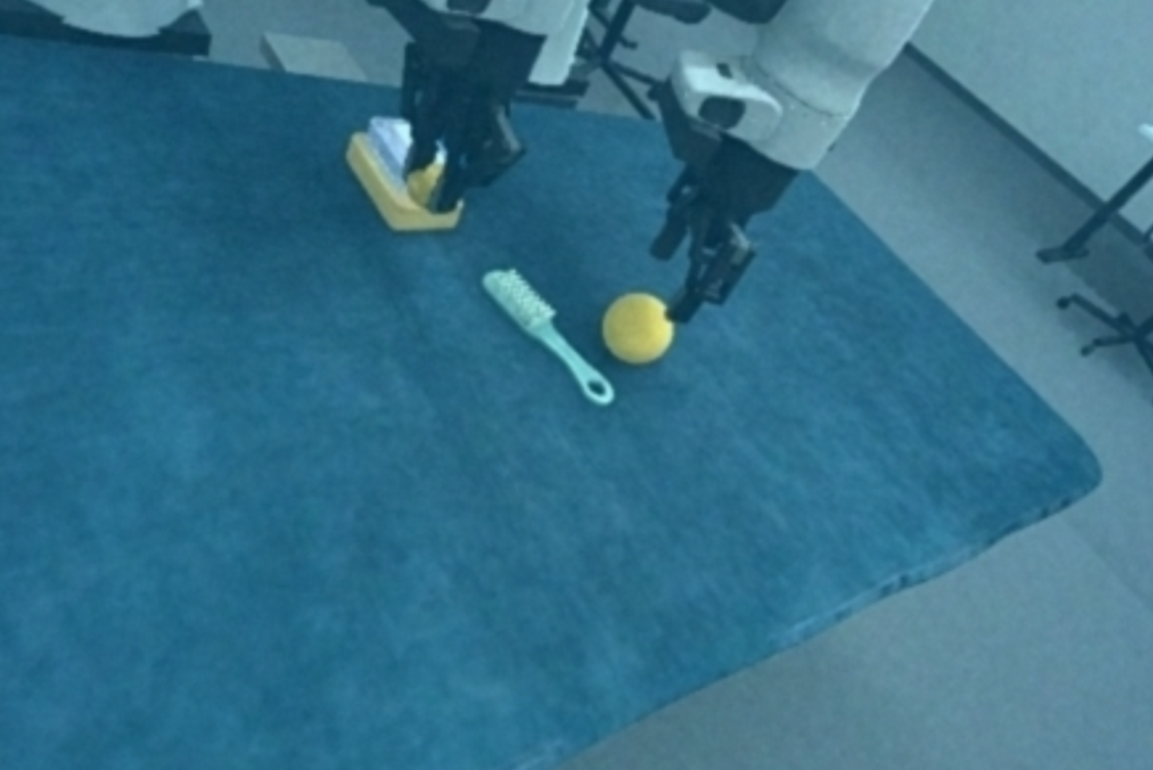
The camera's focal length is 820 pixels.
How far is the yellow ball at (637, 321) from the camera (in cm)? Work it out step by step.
Actual size ≈ 6.2 cm
Edge pixels: (637, 293), (637, 361)
Size in the image = 361 - 293 = 68 px
Depth = focal length × actual size / size in the image = 820 × 6.2 / 68 = 74.8 cm
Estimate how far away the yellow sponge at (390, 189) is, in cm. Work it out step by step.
Actual size ≈ 11.7 cm
Edge pixels: (346, 157), (443, 227)
Size in the image = √((443 - 346)² + (227 - 157)²) = 120 px
Depth = focal length × actual size / size in the image = 820 × 11.7 / 120 = 80.0 cm
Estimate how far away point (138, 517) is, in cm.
46.6
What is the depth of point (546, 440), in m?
0.653
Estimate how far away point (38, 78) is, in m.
0.678
